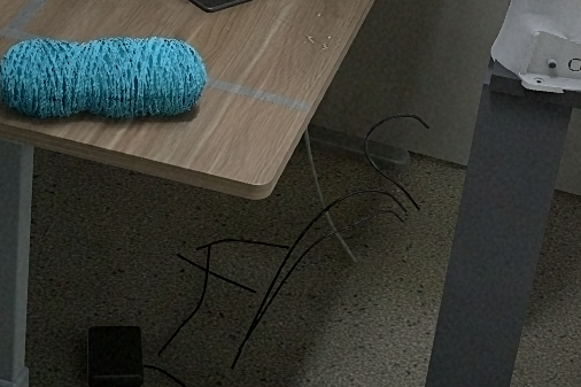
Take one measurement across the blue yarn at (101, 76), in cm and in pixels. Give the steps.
True size ≈ 10.6 cm
Edge pixels: (101, 38), (101, 115)
Size in pixels = 115 - 38 = 77 px
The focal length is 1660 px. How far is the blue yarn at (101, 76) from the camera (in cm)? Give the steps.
Depth = focal length · true size / size in pixels = 1660 · 10.6 / 77 = 228.5 cm
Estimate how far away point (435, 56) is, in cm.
372.2
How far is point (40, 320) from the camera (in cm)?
316.2
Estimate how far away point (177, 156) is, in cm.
221.2
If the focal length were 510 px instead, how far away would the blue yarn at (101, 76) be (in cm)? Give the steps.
Depth = focal length · true size / size in pixels = 510 · 10.6 / 77 = 70.2 cm
